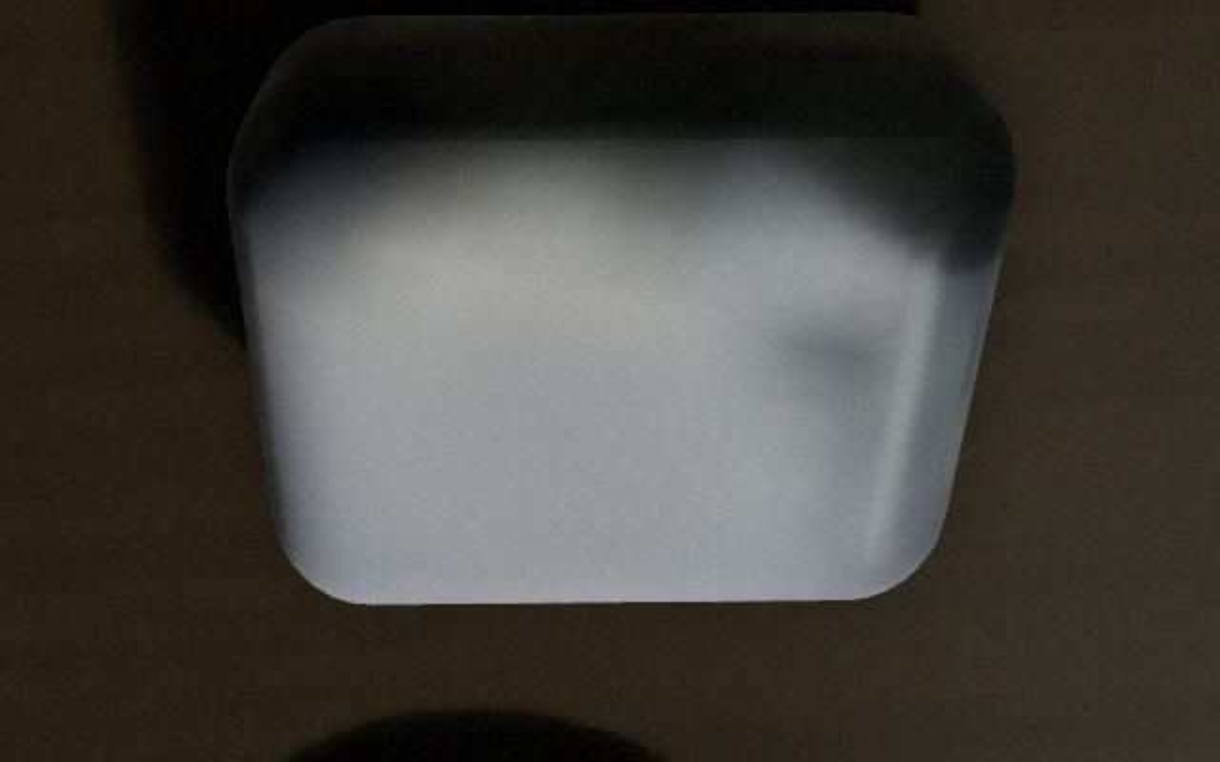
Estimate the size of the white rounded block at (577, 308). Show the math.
Real size ≈ 6.1 cm
Opposite edges: (242, 311), (991, 305)
Apparent size = √((991 - 242)² + (311 - 305)²) = 749 px
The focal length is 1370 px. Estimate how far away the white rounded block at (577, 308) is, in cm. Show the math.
Depth = focal length × real size / apparent size = 1370 × 6.1 / 749 = 11.2 cm
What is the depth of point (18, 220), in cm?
13.8
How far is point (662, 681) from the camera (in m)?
0.18
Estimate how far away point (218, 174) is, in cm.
13.5
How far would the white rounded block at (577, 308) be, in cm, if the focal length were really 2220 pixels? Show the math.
Depth = focal length × real size / apparent size = 2220 × 6.1 / 749 = 18.1 cm
